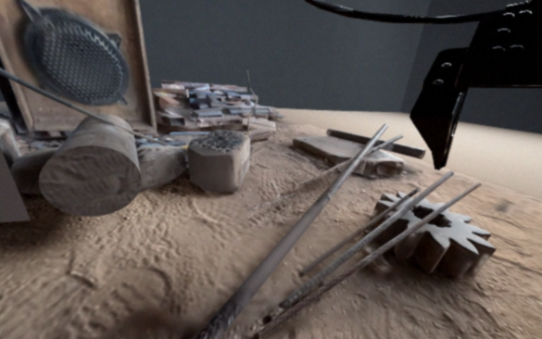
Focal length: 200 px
- Distance of the long thin metal rod seen at (226, 317) from the lens?
- 22.9cm
- dist the spot at (359, 12) to the pitted hexagonal block seen at (222, 153)?
- 36.9cm
- What distance separates the star shaped gear seen at (453, 247) from the camera?
- 35.0cm
- how far away is the pitted hexagonal block seen at (222, 153) from the camera in this shot
- 47.2cm
- Of the two, the thick metal bar seen at (408, 151) and the grey-brown cylinder seen at (80, 179), which is closest to the camera?
- the grey-brown cylinder
